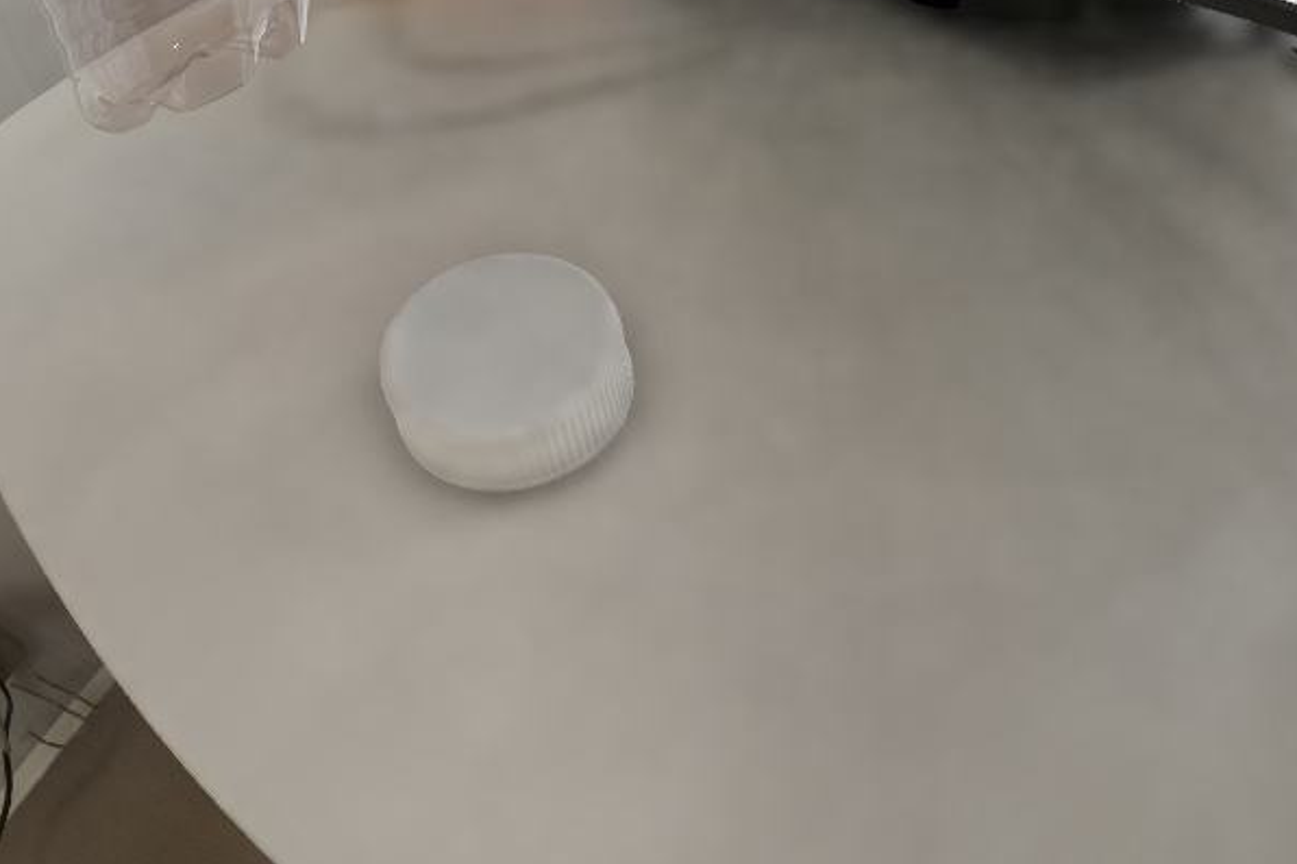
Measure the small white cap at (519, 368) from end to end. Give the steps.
Real span ≈ 2.6 cm
Endpoints: (392, 411), (622, 334)
Apparent span = √((622 - 392)² + (411 - 334)²) = 243 px
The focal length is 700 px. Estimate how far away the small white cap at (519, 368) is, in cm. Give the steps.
Depth = focal length · real span / apparent span = 700 · 2.6 / 243 = 7.5 cm
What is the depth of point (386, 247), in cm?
11.0
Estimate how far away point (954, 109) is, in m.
0.12
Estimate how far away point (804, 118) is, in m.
0.12
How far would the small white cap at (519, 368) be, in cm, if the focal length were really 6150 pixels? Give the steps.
Depth = focal length · real span / apparent span = 6150 · 2.6 / 243 = 65.8 cm
